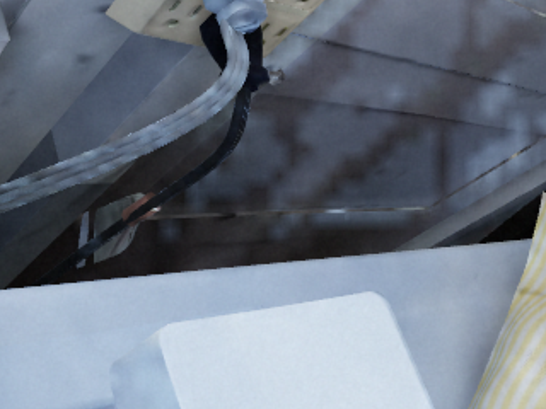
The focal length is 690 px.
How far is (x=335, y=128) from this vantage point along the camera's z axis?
0.770m

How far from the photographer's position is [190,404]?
16.4 cm

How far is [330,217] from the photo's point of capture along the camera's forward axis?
3.490ft

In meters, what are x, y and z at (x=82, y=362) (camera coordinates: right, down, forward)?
(-0.066, 0.054, 0.254)

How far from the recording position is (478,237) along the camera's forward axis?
1686mm

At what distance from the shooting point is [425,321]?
15.80 inches

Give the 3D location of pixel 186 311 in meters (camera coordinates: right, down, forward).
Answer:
(-0.035, 0.042, 0.294)

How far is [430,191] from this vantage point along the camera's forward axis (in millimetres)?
1152

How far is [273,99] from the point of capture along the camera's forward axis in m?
0.651

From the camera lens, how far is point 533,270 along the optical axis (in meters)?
0.447

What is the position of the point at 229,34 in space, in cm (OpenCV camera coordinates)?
(-1.8, -7.2, 28.4)

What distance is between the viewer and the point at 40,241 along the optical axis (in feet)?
1.994
